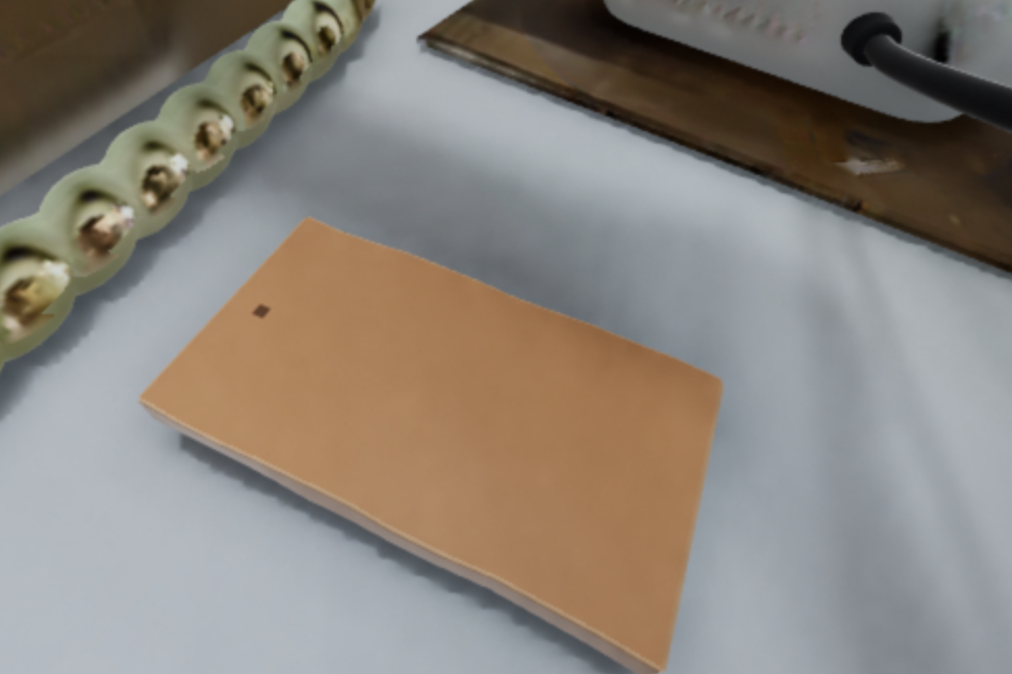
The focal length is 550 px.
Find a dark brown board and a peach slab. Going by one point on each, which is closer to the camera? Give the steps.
Dark brown board: pixel (623, 75), depth ≈ 17.7 cm
Peach slab: pixel (486, 433), depth ≈ 9.1 cm
Compare the depths: 9.1 < 17.7
Closer: peach slab
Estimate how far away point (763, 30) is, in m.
0.17
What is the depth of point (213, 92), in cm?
14.0
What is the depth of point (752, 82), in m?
0.18
